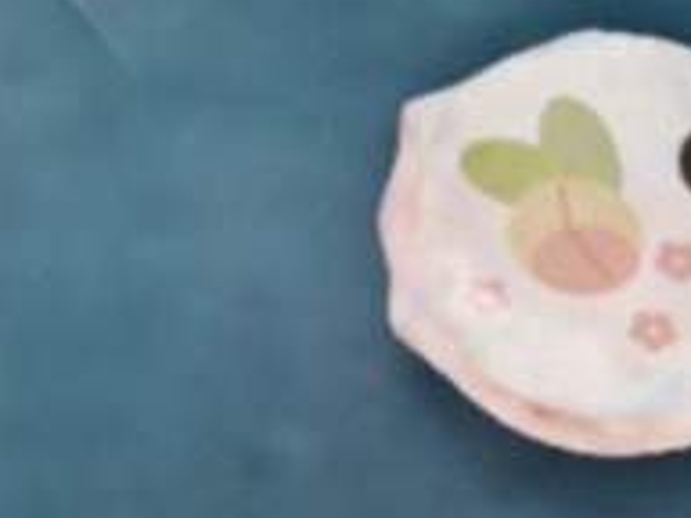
The spot at 253,307 has a depth from the camera of 39.6 centimeters.
The spot at 88,293 appears at a camera distance of 39.9 centimeters.
The depth at the spot at 667,16 is 40.9 centimeters.
The z-distance from the camera to the spot at 336,368 is 39.1 centimeters.
The distance between the camera and the spot at 584,275 comes out to 36.8 centimeters.
From the lens, the spot at 534,196 is about 37.3 centimeters away.
